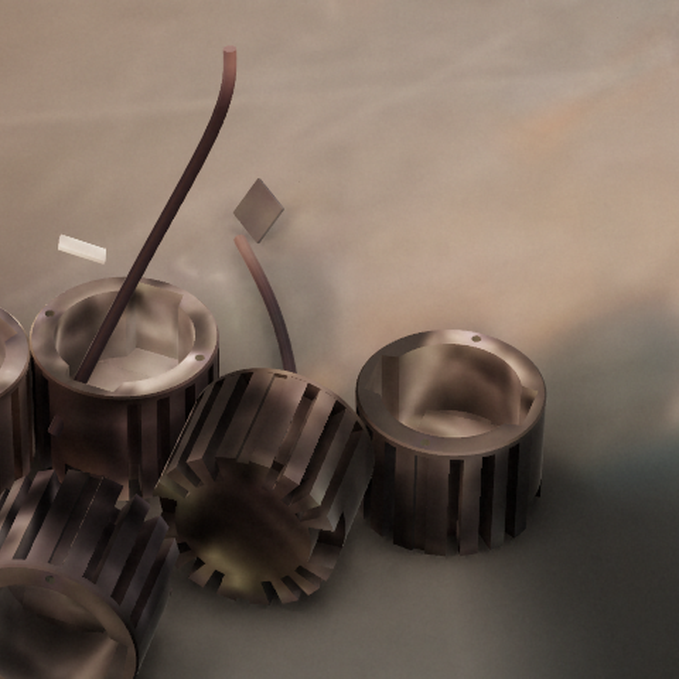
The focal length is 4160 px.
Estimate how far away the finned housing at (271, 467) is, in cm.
107.4
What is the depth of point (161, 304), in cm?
113.4
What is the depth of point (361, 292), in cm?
119.1
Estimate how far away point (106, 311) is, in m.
1.133
